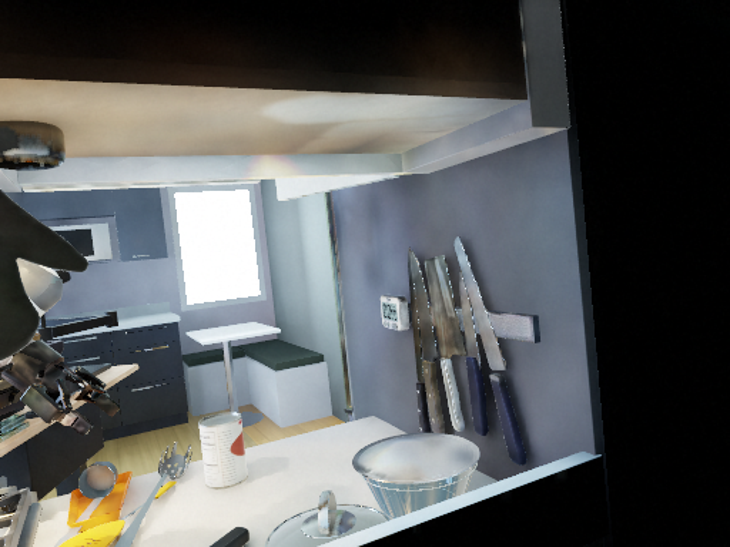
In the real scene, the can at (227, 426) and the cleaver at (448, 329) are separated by forty-two centimetres, point to point.
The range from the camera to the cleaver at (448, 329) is ninety centimetres.
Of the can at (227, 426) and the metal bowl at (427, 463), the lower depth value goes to the metal bowl.
